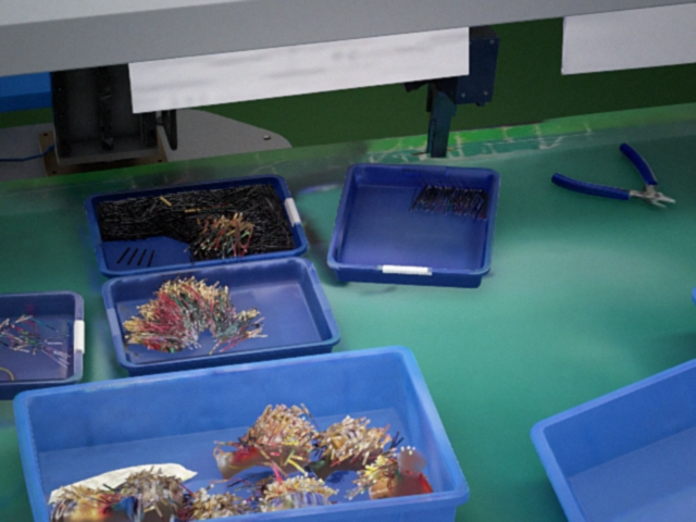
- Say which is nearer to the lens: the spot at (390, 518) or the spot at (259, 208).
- The spot at (390, 518) sits closer.
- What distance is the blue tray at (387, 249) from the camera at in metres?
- Around 2.46 metres.
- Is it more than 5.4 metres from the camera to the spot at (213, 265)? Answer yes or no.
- No
